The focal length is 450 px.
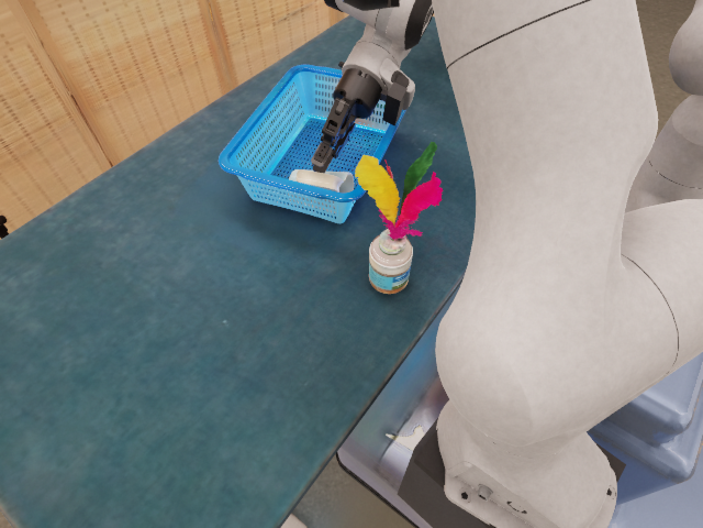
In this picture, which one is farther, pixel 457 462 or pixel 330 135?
pixel 330 135

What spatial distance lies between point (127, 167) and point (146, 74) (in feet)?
2.35

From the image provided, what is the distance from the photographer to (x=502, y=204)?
280 millimetres

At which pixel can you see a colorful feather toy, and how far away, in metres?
(378, 180), 0.569 metres

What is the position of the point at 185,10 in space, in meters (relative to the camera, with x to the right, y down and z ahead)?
(-0.529, -0.805, 1.443)

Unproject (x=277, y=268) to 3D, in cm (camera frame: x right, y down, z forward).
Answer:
(-12.7, 0.9, 78.0)

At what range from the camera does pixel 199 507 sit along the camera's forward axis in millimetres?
566

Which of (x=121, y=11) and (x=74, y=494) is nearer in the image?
(x=74, y=494)

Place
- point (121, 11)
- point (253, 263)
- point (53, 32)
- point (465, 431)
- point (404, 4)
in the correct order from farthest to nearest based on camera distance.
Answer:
point (121, 11) → point (53, 32) → point (253, 263) → point (404, 4) → point (465, 431)

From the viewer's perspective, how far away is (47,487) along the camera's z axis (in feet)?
1.91

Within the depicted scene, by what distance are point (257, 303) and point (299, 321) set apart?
7.9cm

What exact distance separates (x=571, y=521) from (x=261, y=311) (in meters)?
0.49

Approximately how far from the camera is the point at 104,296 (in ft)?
2.47

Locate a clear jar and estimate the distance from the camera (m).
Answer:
(376, 277), 0.719 m

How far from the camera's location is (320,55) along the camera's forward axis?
1.18 m

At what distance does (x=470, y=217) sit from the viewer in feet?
2.77

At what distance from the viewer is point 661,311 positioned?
0.27m

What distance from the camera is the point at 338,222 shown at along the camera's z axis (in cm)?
82.8

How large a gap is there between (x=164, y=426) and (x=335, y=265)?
0.36m
